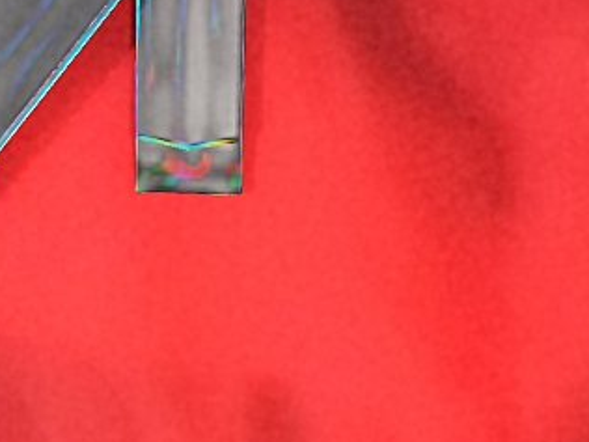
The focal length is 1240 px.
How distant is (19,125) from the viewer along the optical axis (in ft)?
0.37

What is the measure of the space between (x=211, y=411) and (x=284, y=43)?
36mm

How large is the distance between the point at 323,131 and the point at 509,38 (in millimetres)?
19

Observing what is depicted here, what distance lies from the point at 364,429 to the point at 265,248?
0.02m

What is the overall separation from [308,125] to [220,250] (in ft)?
0.05

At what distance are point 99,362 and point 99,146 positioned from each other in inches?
0.83

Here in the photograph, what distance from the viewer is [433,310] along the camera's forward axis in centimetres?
11.9

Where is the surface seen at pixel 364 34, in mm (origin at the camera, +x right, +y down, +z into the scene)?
(6, -17, 115)

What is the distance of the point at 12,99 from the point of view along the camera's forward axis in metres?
0.11

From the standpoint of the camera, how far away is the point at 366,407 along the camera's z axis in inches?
4.75

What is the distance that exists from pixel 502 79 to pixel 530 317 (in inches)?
0.91

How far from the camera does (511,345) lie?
120 millimetres

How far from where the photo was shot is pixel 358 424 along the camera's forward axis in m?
0.12

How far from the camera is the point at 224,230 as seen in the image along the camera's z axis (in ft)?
0.39

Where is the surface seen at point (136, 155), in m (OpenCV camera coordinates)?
(-0.015, -0.006, 0.115)

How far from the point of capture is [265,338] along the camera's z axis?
11.9 centimetres

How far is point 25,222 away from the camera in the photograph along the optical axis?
0.12 m

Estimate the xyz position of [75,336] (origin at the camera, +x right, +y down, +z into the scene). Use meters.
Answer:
(-0.021, 0.011, 0.119)
